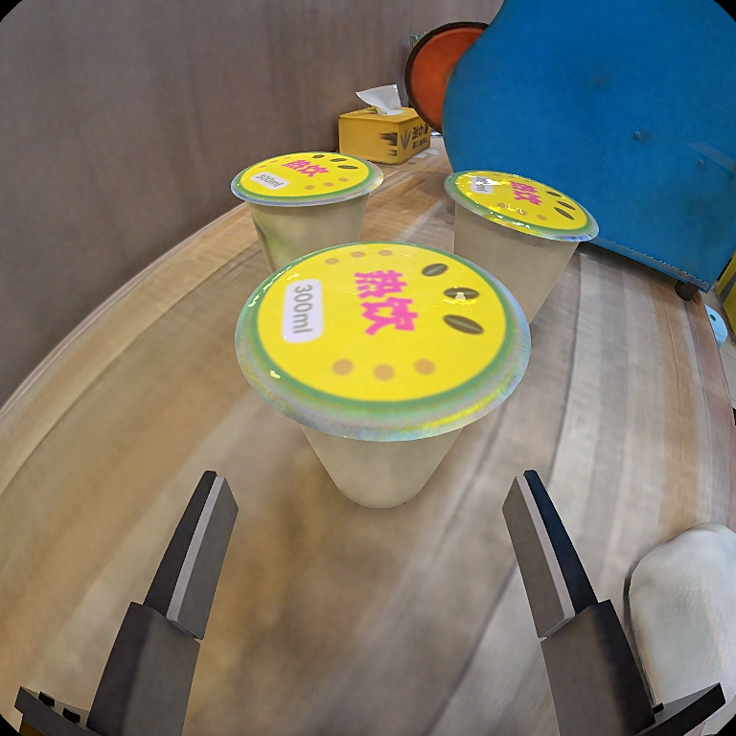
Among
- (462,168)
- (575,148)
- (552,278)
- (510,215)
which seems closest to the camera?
(510,215)

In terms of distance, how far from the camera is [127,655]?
4.2 cm

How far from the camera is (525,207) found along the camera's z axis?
154mm

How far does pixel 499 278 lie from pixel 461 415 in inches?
4.94

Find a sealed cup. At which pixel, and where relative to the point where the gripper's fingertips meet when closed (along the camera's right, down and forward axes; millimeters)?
[403, 312], offset (10, -57, 1)

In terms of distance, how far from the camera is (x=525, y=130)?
243 millimetres

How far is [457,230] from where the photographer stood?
18.5 centimetres

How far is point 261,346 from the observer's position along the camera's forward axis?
96 mm

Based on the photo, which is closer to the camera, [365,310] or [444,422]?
[444,422]

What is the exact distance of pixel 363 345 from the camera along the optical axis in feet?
0.31

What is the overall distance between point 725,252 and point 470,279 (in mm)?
386

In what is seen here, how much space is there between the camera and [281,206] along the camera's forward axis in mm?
168

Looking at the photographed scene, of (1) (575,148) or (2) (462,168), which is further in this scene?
(2) (462,168)

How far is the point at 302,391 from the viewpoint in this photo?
0.09 metres

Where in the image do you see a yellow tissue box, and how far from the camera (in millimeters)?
(373, 137), 452 millimeters

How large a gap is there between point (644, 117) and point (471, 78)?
0.535ft

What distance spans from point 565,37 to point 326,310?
1.031 ft

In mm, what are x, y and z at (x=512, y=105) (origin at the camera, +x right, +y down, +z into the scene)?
(128, -232, 229)

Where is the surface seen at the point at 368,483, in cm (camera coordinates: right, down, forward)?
(0.0, 4.4, 12.9)
